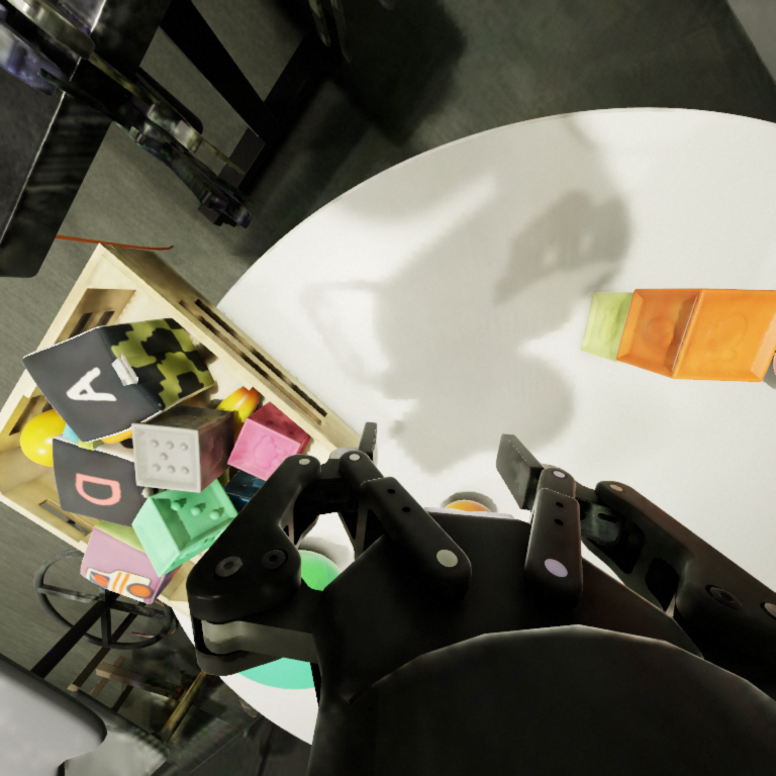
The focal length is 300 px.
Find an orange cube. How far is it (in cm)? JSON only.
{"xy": [728, 348], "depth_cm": 18.0}
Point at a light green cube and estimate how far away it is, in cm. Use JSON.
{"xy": [609, 329], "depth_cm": 24.8}
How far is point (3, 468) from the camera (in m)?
0.306
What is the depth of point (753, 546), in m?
0.349
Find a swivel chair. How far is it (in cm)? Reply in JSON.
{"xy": [28, 699], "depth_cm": 74.1}
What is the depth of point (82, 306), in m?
0.246
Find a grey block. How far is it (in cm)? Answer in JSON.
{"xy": [195, 435], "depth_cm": 23.4}
